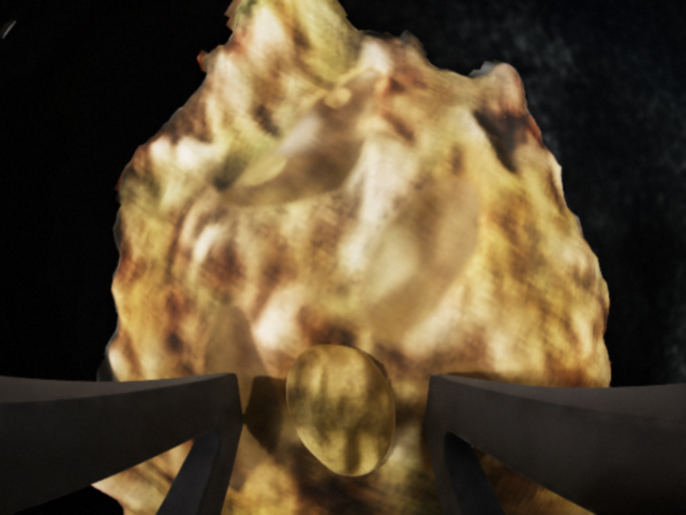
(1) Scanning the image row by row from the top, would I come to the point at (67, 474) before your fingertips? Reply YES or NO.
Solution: NO.
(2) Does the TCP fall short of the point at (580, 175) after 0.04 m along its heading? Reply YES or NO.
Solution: NO.
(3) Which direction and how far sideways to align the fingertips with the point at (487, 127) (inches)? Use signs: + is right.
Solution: 2
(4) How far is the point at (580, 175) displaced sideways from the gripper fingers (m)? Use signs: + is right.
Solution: 0.09
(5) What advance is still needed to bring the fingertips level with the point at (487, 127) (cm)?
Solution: 2
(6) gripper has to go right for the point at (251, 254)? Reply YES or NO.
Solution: NO.
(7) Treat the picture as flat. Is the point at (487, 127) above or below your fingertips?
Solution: Above.
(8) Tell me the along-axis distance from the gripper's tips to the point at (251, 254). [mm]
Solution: 12
